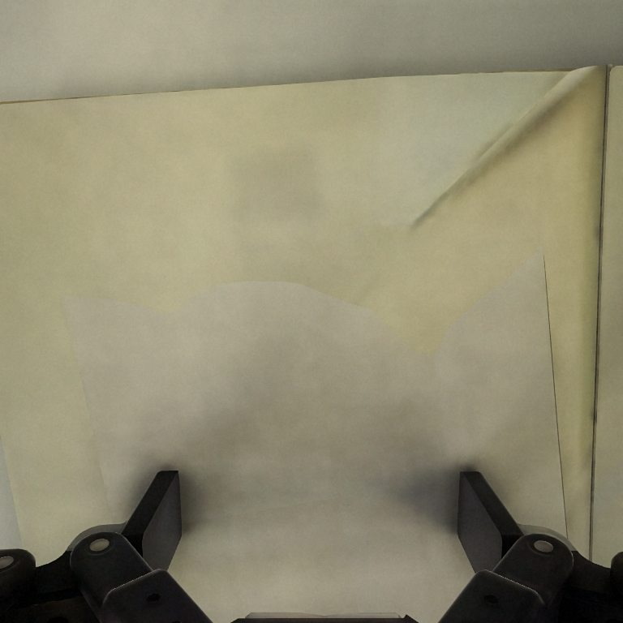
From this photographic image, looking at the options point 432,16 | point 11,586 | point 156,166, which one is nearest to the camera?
point 11,586

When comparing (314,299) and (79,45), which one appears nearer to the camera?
(314,299)

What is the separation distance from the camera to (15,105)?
0.454ft

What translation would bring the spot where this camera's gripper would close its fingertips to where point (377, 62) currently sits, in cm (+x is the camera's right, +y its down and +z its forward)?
(2.1, -14.3, 0.5)

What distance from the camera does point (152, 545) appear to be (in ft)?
0.43

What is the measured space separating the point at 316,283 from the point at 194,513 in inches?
3.20

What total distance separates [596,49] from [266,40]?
0.11 metres

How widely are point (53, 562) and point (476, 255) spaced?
0.13 metres

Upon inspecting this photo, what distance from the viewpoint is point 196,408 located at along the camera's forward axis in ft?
0.51

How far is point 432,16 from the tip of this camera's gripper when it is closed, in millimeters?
162

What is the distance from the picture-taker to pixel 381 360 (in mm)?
152

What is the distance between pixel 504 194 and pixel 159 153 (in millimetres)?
97

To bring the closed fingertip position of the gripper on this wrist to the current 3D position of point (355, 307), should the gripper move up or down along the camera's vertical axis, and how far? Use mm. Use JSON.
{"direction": "up", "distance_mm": 58}

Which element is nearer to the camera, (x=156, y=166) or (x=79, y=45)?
(x=156, y=166)

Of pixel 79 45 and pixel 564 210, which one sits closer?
pixel 564 210

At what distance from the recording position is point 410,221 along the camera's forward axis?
145 millimetres

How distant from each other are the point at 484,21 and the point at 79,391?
0.589 feet

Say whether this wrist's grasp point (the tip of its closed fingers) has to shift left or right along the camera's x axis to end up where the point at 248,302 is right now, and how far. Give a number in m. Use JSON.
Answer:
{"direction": "left", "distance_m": 0.020}

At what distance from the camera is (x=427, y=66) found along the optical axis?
0.18 metres

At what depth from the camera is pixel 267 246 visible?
146 millimetres

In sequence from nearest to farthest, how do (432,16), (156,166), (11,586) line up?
(11,586), (156,166), (432,16)

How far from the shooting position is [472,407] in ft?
0.51

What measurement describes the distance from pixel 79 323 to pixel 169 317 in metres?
0.03

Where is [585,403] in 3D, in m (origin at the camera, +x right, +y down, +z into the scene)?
(0.085, 0.028, 0.159)

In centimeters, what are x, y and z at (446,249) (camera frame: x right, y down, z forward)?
(3.9, -1.8, 14.7)

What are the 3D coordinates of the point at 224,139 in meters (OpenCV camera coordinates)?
(-0.024, -0.047, 0.141)

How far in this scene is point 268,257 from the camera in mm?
147
